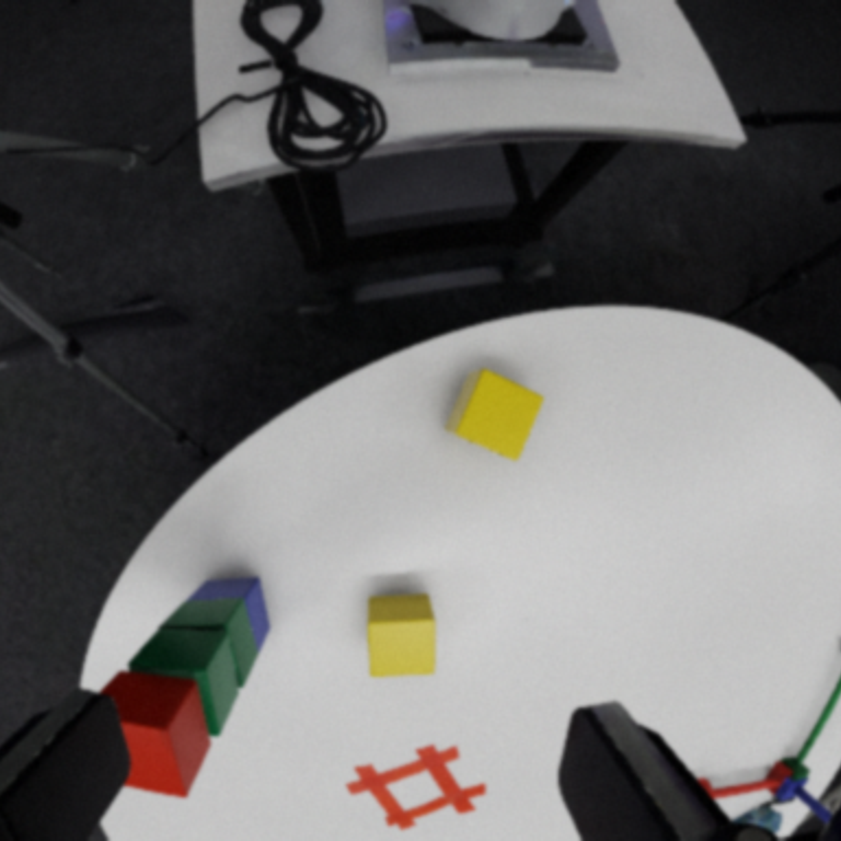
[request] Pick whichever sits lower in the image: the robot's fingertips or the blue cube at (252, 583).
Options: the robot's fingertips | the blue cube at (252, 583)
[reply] the robot's fingertips
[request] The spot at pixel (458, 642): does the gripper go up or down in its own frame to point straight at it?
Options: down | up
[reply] down
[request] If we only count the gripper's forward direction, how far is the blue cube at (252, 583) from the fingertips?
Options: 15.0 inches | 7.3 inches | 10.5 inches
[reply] 10.5 inches
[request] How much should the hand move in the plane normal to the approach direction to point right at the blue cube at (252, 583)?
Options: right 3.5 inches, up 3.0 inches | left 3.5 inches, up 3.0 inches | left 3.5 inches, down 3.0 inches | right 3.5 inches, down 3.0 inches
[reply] left 3.5 inches, down 3.0 inches
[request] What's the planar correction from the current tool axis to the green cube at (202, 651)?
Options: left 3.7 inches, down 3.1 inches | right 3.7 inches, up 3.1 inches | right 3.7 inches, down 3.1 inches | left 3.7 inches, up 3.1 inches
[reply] left 3.7 inches, down 3.1 inches
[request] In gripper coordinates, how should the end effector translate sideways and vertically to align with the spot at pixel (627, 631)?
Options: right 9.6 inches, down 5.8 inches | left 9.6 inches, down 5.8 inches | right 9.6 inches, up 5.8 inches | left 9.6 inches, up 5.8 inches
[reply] right 9.6 inches, down 5.8 inches
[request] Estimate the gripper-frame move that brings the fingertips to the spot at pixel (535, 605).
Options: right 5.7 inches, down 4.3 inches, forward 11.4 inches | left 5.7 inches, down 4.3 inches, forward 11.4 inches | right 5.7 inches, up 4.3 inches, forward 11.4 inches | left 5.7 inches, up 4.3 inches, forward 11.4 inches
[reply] right 5.7 inches, down 4.3 inches, forward 11.4 inches
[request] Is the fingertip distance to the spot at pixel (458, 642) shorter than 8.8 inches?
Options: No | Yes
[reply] No
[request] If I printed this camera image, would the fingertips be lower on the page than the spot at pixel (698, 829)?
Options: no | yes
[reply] no
